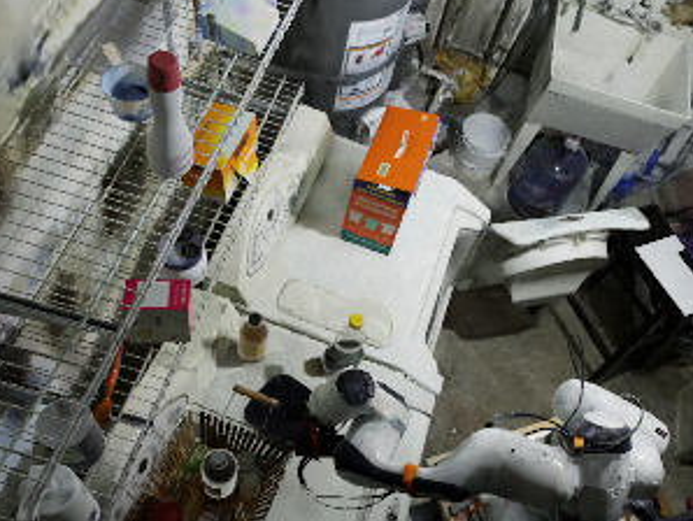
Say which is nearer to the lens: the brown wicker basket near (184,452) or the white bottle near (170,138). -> white bottle
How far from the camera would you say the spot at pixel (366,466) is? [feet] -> 4.0
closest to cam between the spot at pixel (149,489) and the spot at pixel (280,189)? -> spot at pixel (149,489)
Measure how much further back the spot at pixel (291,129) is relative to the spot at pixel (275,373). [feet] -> 1.1
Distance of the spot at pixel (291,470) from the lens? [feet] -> 5.3
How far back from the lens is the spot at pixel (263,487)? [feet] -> 5.1
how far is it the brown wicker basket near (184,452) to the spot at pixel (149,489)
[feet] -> 0.4
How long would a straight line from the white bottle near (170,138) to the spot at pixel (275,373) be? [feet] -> 2.7
